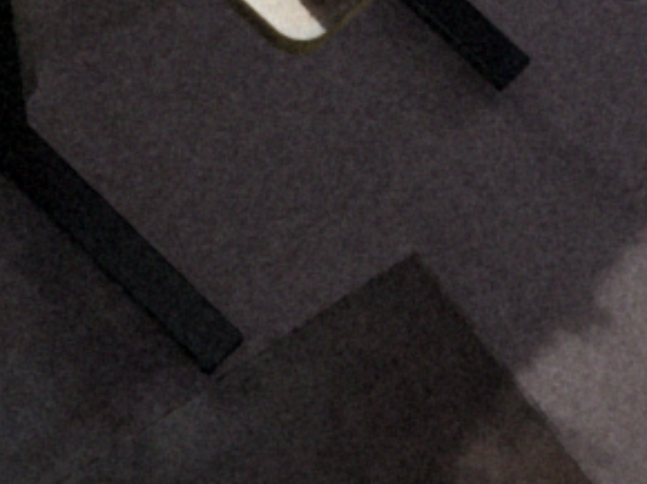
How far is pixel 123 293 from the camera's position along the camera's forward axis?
5.852 feet

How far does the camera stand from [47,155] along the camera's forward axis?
5.968 feet

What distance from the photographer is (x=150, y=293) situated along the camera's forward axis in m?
1.777

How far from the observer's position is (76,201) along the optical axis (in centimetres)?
180.3

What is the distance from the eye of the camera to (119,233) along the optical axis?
5.904 feet

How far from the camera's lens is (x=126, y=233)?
70.94 inches
